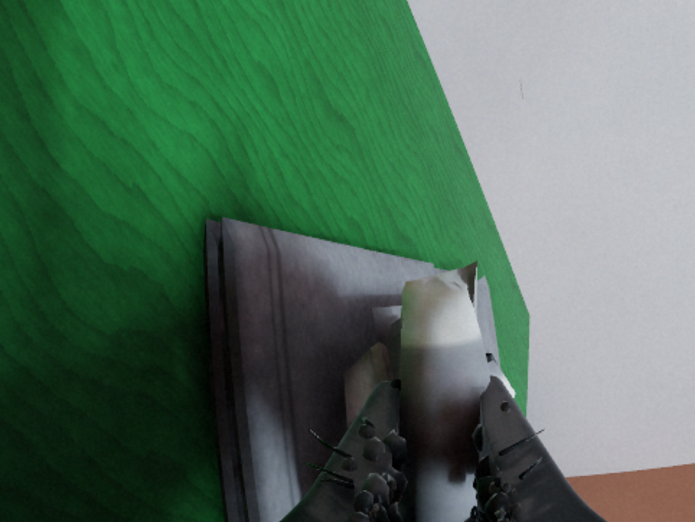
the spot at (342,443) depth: 7.2 centimetres.
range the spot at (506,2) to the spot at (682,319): 41.7 centimetres.
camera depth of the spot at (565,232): 58.5 centimetres.
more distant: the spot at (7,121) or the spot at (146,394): The spot at (146,394).
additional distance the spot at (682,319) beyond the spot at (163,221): 50.7 centimetres.
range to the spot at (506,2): 43.4 centimetres.
